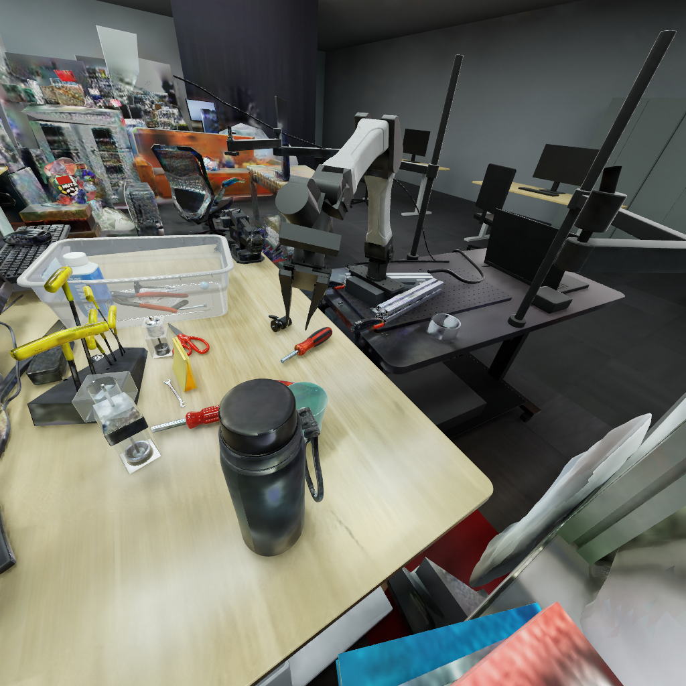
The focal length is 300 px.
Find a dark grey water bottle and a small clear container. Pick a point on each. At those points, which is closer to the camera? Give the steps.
Dark grey water bottle: pixel (260, 498), depth: about 27.9 cm
Small clear container: pixel (157, 347), depth: about 62.3 cm
Comparison: 27.9 < 62.3
Closer: dark grey water bottle
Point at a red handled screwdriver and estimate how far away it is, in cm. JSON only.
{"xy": [208, 419], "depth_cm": 50.2}
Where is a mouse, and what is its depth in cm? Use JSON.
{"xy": [17, 237], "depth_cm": 85.2}
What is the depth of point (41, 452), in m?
0.450
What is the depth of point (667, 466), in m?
0.302
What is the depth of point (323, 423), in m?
0.538
